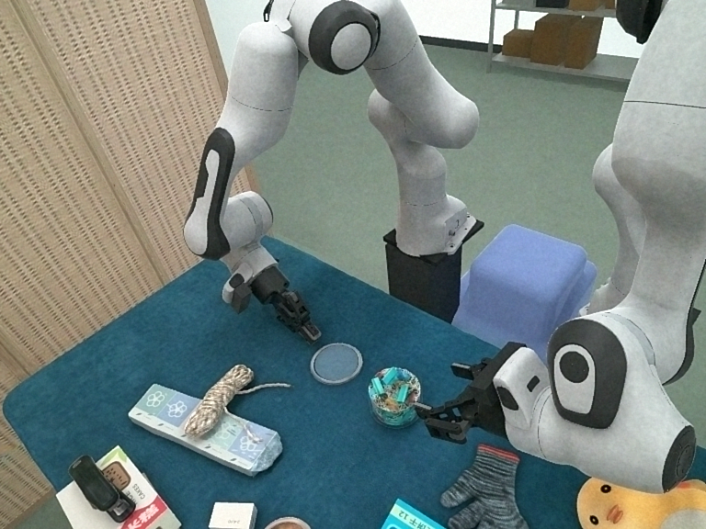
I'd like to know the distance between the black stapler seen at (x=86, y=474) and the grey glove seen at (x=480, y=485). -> Close to 605 mm.
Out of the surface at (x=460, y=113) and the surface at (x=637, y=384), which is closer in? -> The surface at (x=637, y=384), by the look of it.
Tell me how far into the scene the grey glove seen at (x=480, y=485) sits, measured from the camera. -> Estimated at 752 mm.
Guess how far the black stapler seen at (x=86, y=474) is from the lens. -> Depth: 740 mm.
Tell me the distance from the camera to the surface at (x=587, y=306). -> I'd say 997 mm.
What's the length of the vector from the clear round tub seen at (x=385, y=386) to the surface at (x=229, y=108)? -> Estimated: 539 mm.
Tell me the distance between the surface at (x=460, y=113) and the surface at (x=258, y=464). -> roughly 729 mm
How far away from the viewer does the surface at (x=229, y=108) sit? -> About 786 mm.
